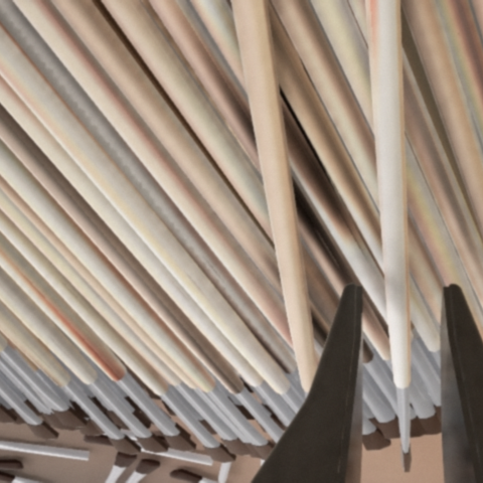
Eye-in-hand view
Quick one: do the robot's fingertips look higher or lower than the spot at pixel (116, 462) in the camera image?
higher
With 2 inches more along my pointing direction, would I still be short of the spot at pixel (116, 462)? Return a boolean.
true
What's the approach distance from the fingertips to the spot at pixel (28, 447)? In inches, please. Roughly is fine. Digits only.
3
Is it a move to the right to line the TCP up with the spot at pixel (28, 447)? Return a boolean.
false
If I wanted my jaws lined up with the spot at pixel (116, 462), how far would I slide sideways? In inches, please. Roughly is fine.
left by 3
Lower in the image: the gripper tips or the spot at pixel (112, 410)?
the spot at pixel (112, 410)
